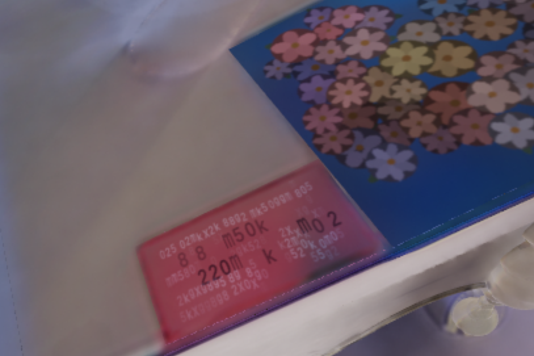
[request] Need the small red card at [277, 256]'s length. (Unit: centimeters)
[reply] 9.3 cm
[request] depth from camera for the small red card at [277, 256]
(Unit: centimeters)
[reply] 17.2 cm
